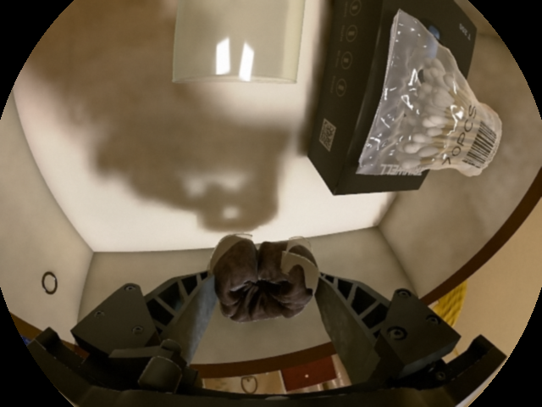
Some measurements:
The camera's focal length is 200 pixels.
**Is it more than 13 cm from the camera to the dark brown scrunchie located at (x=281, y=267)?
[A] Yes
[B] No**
B

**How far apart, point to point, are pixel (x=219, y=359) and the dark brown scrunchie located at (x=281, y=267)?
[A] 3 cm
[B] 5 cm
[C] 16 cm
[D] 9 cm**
D

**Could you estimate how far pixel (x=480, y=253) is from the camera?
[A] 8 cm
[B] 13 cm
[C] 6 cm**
A

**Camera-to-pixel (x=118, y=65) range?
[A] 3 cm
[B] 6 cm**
B

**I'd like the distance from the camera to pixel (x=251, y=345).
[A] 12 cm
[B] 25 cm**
A

